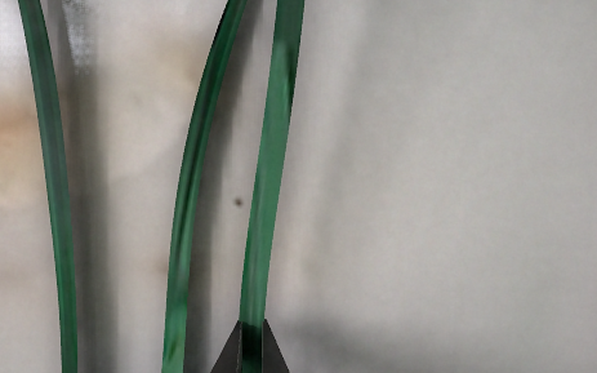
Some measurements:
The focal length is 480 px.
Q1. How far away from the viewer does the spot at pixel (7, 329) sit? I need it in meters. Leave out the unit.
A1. 0.145

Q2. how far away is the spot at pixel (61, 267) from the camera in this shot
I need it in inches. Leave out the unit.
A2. 5.5

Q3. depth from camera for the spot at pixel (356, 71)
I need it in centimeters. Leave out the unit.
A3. 15.0

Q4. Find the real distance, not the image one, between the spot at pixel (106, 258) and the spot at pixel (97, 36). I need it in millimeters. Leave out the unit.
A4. 70

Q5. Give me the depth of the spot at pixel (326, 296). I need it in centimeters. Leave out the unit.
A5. 15.1

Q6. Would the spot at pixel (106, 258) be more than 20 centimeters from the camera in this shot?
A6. nope

